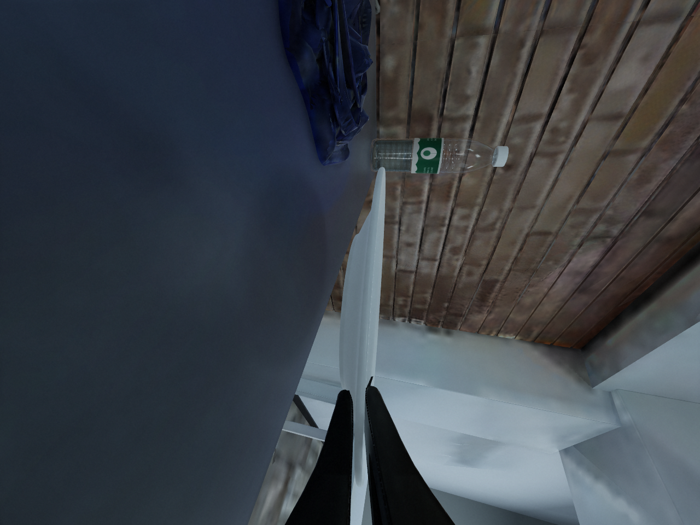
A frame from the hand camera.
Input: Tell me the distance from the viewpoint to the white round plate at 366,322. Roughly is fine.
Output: Somewhere near 7 cm.
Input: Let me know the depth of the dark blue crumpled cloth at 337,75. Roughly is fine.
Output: 19 cm from the camera.
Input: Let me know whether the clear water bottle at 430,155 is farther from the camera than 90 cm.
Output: Nope.
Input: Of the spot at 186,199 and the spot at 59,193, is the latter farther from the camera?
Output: Nope.
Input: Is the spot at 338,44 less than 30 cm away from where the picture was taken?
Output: Yep.
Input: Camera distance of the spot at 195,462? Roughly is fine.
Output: Approximately 12 cm.
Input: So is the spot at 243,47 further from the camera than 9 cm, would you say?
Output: Yep.
